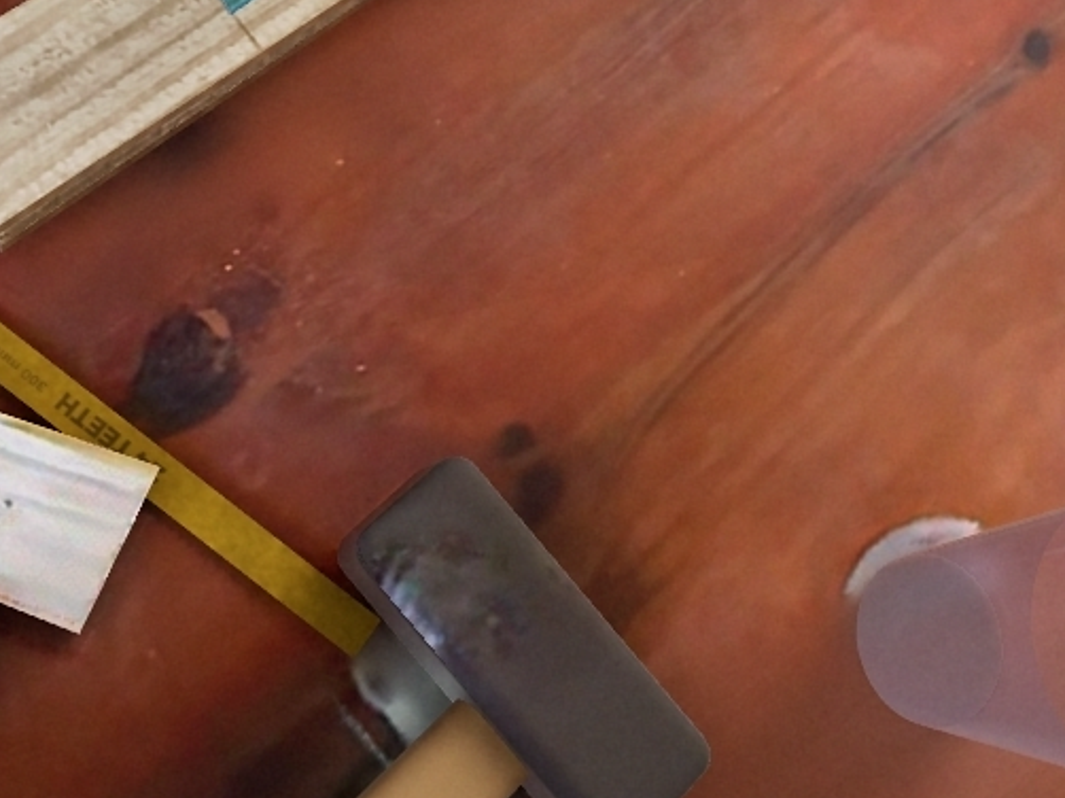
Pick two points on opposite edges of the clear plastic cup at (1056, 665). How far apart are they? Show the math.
True size ≈ 6.3 cm
Endpoints: (1056, 509), (1056, 766)
Size in pixels = 766 - 509 = 257 px
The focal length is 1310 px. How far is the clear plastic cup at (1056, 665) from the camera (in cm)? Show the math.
Distance = focal length · true size / size in pixels = 1310 · 6.3 / 257 = 32.1 cm
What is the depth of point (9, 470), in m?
0.336
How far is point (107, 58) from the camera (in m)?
0.359
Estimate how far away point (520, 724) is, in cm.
32.5
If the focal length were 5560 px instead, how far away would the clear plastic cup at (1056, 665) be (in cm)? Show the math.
Distance = focal length · true size / size in pixels = 5560 · 6.3 / 257 = 136.3 cm
